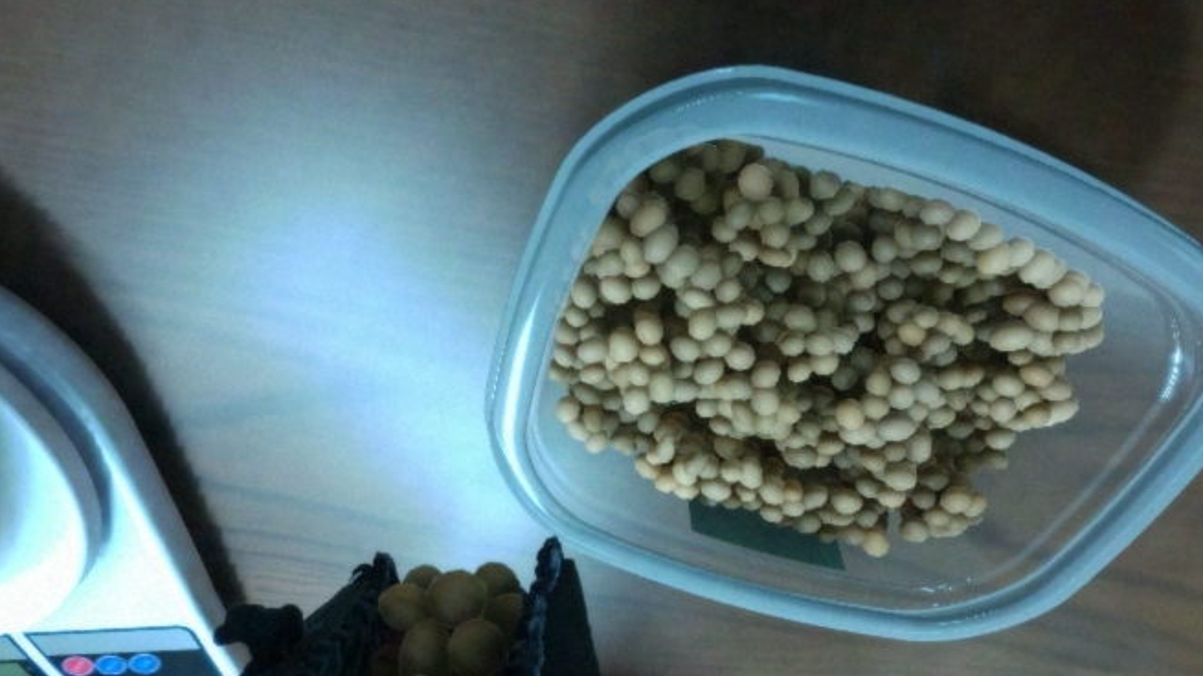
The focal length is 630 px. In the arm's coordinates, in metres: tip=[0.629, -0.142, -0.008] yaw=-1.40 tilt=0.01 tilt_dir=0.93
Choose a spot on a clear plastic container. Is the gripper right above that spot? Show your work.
Clear plastic container: at (1192, 383)
Where the gripper would land: (510, 422)
Gap right in the picture: about 0.152 m
Gap up in the picture: about 0.006 m
Picture right, in the arm's axes = (cos(yaw), sin(yaw)) = (cos(-1.40), sin(-1.40)) = (0.170, -0.985)
Picture up, in the arm's axes = (-sin(yaw), cos(yaw)) = (0.985, 0.170)
Move = gap right * picture right + gap up * picture up = 0.152 * (0.170, -0.985) + 0.006 * (0.985, 0.170) = (0.032, -0.149) m
New position = tip + move = (0.629, -0.142) + (0.032, -0.149) = (0.661, -0.291) m
Distance to move = sqrt(0.032^2 + (-0.149)^2) = 0.152 m
Lined up (within 0.02 m)? 0.152 >= 0.02, so no
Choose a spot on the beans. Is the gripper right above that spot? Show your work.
Beans: at (943, 252)
Where the gripper would land: (510, 422)
Gap right in the picture: about 0.109 m
Gap up in the picture: about 0.026 m
Picture right, in the arm's axes = (cos(yaw), sin(yaw)) = (cos(-1.40), sin(-1.40)) = (0.170, -0.985)
Picture up, in the arm's axes = (-sin(yaw), cos(yaw)) = (0.985, 0.170)
Move = gap right * picture right + gap up * picture up = 0.109 * (0.170, -0.985) + 0.026 * (0.985, 0.170) = (0.044, -0.103) m
New position = tip + move = (0.629, -0.142) + (0.044, -0.103) = (0.673, -0.245) m
Distance to move = sqrt(0.044^2 + (-0.103)^2) = 0.112 m
Lined up (within 0.02 m)? 0.112 >= 0.02, so no
